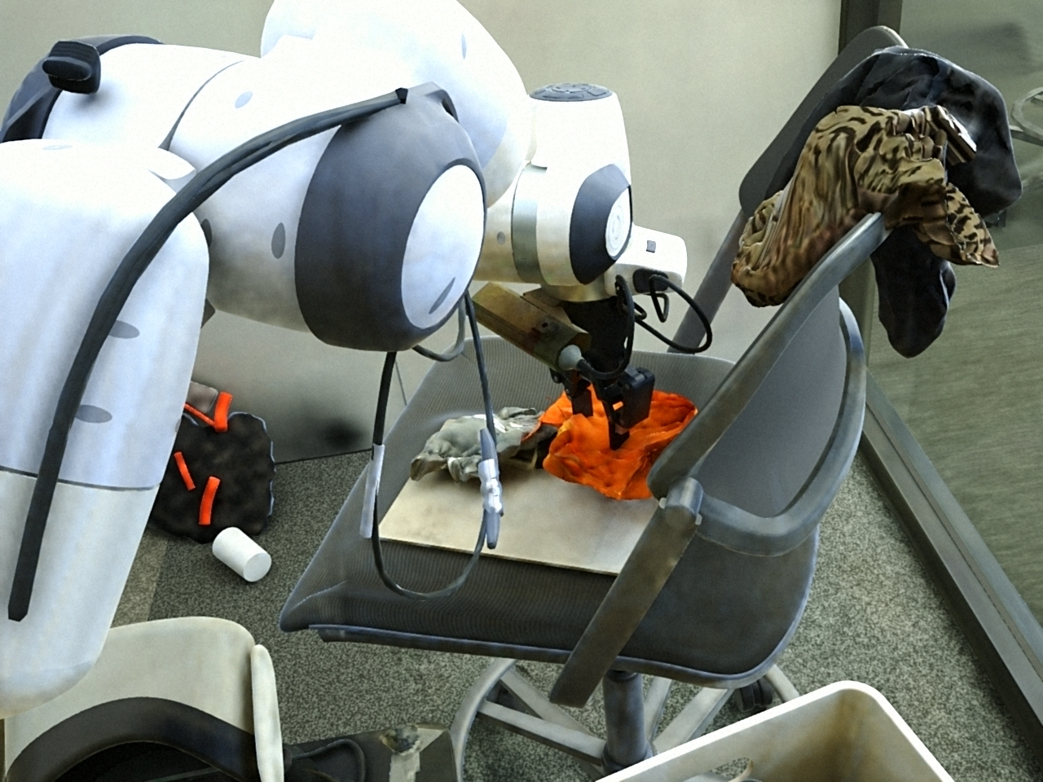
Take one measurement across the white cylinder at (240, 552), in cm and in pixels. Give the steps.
Real size ≈ 12.8 cm
Opposite edges: (217, 535), (266, 572)
Apparent size = sqrt((266 - 217)^2 + (572 - 535)^2) = 61 px
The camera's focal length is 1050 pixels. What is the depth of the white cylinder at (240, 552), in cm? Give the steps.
Depth = focal length * real size / apparent size = 1050 * 12.8 / 61 = 220.3 cm
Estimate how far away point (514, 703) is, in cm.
175.5
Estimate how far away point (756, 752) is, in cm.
77.0
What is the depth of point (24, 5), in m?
1.83
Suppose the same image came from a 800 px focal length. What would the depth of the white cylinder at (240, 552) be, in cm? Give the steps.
Depth = focal length * real size / apparent size = 800 * 12.8 / 61 = 167.9 cm
